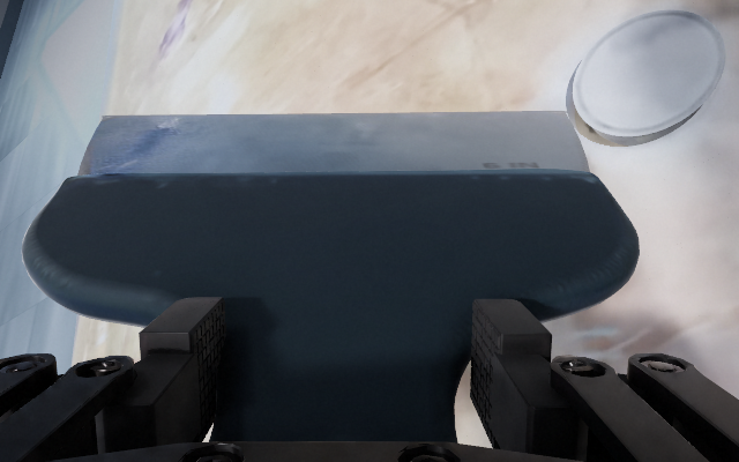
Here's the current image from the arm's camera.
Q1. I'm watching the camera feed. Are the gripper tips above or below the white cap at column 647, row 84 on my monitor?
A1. below

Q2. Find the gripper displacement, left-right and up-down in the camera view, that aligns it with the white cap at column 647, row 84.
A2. right by 10.4 centimeters, then up by 5.5 centimeters

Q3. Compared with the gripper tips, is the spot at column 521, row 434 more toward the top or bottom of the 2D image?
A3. bottom

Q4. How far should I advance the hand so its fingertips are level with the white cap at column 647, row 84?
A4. around 11.8 centimeters

